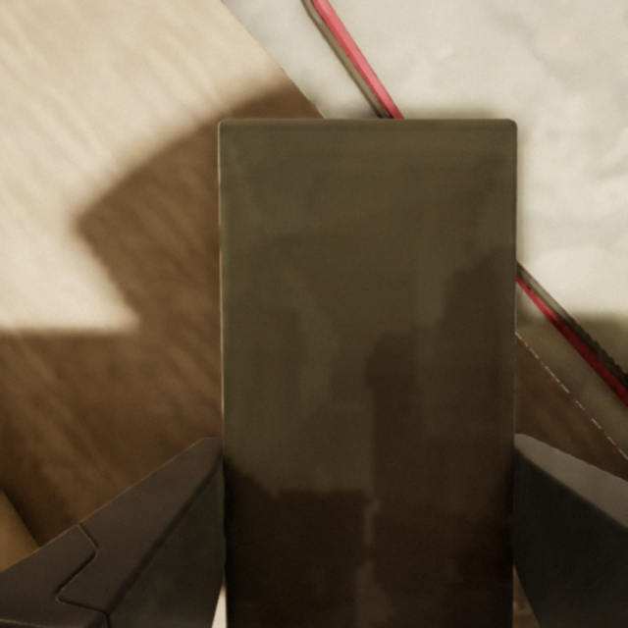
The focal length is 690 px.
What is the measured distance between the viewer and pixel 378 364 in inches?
3.82

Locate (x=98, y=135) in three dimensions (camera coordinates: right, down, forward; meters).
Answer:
(-0.047, -0.039, 0.151)

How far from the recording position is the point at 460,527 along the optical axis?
99 millimetres

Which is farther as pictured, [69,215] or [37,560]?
[69,215]

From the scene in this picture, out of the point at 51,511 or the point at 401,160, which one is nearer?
the point at 401,160

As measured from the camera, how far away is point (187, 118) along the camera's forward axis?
15.2cm

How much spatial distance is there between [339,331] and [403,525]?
0.030m

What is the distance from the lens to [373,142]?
9.5 cm

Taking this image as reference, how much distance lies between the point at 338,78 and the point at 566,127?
60 millimetres

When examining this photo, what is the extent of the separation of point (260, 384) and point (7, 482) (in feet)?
0.293

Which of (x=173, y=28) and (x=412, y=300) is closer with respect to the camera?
(x=412, y=300)

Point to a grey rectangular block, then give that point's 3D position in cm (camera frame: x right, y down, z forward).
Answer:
[320,468], at (0.1, 2.2, 9.7)

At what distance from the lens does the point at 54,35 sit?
0.149 meters

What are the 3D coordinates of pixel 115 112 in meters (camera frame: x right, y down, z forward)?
(-0.044, -0.044, 0.151)

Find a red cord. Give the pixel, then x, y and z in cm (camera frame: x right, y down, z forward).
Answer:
(366,82), at (1.3, -5.7, 17.0)

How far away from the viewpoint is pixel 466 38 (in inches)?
6.85

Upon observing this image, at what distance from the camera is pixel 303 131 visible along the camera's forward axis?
95 mm

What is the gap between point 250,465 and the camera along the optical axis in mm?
97

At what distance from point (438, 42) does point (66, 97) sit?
3.59 inches
